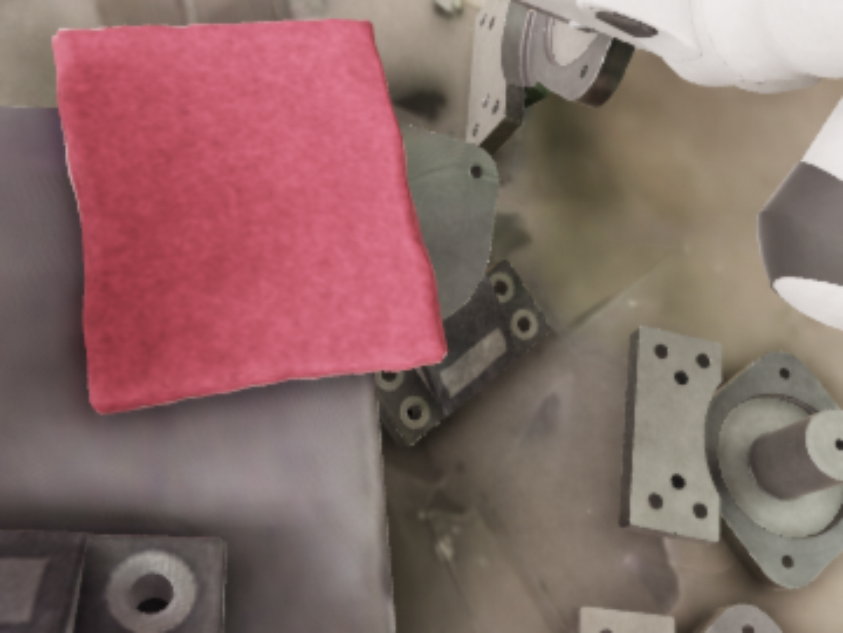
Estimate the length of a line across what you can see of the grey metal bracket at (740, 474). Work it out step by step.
Actual size ≈ 14.7 cm
Edges: (727, 545), (762, 356)
Apparent size = √((762 − 727)² + (545 − 356)²) = 192 px
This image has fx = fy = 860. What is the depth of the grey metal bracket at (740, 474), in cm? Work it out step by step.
Distance = focal length × actual size ÷ apparent size = 860 × 14.7 ÷ 192 = 65.8 cm
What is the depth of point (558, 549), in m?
0.597
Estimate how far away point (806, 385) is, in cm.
65.1
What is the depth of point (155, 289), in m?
0.265
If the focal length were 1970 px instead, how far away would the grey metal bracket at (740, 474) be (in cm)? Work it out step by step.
Distance = focal length × actual size ÷ apparent size = 1970 × 14.7 ÷ 192 = 150.8 cm
